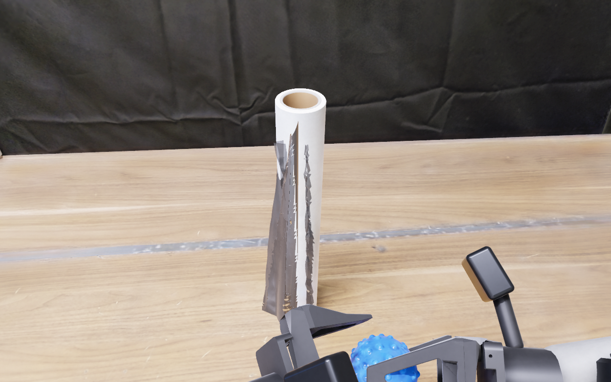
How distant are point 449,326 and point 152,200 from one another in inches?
20.04

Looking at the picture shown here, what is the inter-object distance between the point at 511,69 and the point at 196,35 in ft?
1.971

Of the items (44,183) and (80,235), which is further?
(44,183)

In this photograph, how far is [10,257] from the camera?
2.155ft

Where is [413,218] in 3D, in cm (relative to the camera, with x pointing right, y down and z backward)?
(17.8, 4.5, -73.3)

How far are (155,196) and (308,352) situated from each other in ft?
1.693

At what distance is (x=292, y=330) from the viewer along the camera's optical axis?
13.58 inches

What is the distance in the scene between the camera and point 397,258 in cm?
66.4

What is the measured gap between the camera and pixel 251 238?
693mm

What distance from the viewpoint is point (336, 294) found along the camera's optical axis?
24.10 inches

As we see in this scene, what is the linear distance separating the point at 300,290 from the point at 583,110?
791 millimetres

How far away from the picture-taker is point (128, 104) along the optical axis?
806 millimetres

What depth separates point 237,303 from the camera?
0.599 meters

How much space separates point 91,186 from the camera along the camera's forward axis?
0.785m

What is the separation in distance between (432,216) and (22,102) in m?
0.740

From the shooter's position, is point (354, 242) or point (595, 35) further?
point (595, 35)

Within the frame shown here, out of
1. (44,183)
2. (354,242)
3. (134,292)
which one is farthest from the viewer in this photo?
(44,183)

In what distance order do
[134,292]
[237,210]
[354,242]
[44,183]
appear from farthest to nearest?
1. [44,183]
2. [237,210]
3. [354,242]
4. [134,292]

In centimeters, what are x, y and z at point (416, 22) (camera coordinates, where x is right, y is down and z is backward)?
(19.5, -29.7, -78.3)

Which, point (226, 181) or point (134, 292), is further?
point (226, 181)

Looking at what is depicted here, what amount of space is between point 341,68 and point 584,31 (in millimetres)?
471

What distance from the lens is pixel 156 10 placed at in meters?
0.713

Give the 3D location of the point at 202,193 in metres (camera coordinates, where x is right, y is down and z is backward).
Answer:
(-0.180, 0.004, -0.776)
